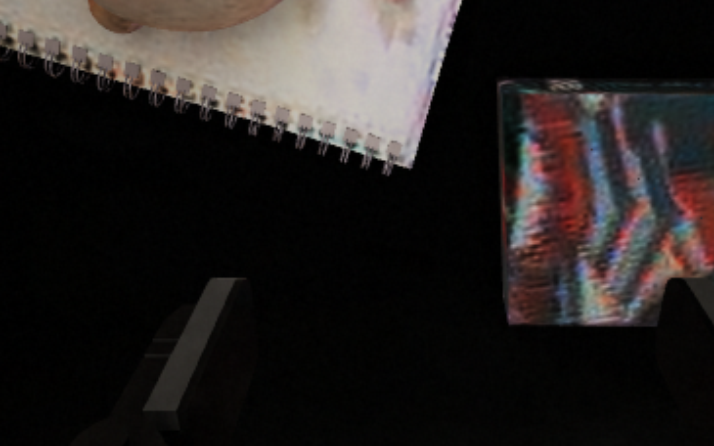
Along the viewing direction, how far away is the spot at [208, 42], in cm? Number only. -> 21
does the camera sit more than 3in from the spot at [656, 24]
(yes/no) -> Yes.
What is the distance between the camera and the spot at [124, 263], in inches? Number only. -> 11
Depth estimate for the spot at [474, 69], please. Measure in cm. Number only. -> 22
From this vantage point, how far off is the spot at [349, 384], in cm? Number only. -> 29
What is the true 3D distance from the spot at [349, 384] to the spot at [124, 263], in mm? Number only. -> 110
